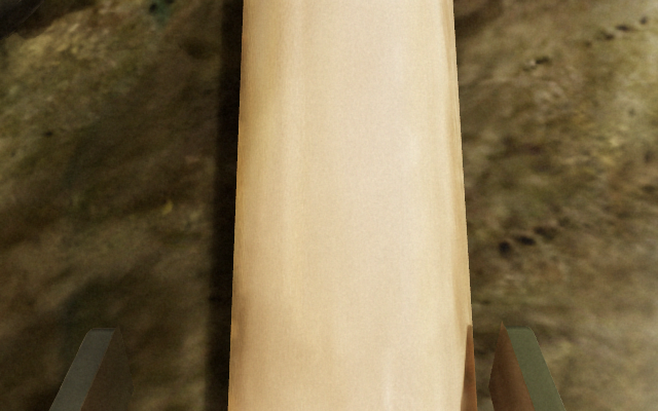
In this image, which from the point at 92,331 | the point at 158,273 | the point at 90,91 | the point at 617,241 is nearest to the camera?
the point at 92,331

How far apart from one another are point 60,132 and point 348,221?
14.8 cm

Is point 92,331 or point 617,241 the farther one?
point 617,241

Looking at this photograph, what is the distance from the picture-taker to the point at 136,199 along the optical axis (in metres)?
0.22

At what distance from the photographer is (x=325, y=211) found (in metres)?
0.14

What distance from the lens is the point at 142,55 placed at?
0.23 metres

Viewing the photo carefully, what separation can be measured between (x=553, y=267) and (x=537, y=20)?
0.283ft

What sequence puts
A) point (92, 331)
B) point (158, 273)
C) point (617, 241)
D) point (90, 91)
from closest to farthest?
point (92, 331)
point (617, 241)
point (158, 273)
point (90, 91)

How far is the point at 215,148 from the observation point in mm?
217

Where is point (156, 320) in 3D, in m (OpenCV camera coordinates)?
(-0.059, 0.039, 0.205)

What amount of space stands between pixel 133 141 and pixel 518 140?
5.47 inches

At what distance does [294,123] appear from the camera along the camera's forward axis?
5.70 inches

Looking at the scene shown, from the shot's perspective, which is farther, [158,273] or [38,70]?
[38,70]

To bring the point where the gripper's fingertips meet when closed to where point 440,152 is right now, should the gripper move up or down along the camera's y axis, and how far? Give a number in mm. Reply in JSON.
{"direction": "up", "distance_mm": 41}

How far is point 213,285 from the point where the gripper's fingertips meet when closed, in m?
0.07

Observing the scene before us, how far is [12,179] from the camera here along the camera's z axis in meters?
0.23

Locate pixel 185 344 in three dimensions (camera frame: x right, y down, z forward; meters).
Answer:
(-0.048, 0.047, 0.201)

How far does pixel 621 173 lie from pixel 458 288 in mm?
82

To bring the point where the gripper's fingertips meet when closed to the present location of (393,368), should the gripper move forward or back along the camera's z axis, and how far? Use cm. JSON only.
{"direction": "back", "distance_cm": 2.0}

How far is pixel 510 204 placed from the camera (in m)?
0.19

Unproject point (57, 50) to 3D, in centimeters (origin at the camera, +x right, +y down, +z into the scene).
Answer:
(-11.0, -6.2, 24.1)

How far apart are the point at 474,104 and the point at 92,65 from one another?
14.8cm

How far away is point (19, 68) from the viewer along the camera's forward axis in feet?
0.79

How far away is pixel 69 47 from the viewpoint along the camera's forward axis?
0.787 feet

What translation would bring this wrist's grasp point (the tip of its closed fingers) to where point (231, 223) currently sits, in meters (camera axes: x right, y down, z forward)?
(-0.030, -0.022, 0.060)

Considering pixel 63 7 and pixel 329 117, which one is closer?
pixel 329 117
